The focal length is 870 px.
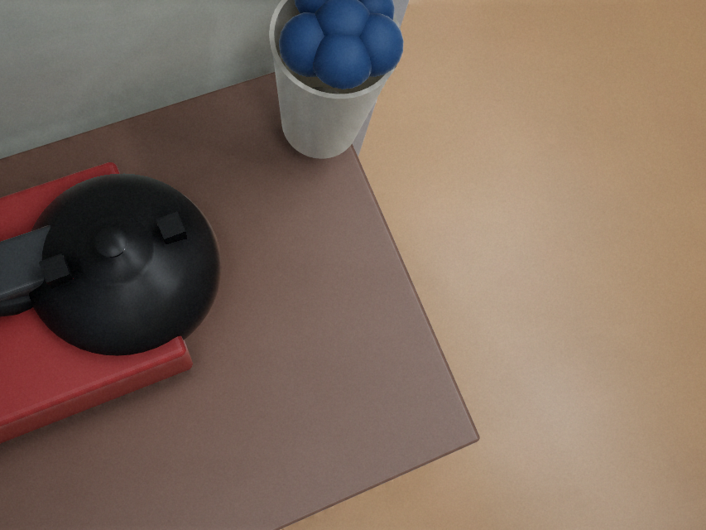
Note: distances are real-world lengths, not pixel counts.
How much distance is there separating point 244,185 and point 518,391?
0.681 meters

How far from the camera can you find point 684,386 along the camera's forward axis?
1.172m

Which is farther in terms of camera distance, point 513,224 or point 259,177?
point 513,224

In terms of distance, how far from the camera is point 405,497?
1.094m

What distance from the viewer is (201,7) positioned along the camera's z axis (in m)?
0.520

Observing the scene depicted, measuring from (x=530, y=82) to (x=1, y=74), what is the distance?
899mm

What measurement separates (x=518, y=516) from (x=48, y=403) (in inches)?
30.84

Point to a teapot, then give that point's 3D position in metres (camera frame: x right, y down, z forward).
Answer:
(160, 262), at (-0.102, -0.002, 0.463)

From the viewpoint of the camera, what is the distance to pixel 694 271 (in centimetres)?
121.6

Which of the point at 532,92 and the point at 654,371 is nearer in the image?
the point at 654,371

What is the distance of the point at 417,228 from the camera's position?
118.5cm

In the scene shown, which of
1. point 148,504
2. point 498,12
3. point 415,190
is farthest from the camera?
point 498,12

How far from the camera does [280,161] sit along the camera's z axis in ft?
1.889

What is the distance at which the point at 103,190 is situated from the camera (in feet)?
1.557

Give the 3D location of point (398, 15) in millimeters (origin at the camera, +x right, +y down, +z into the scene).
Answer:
(32, -174, 606)

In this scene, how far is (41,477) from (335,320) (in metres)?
0.196

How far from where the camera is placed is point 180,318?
46.9 centimetres

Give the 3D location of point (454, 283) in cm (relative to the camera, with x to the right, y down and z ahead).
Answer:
(13.8, 2.5, 117.1)
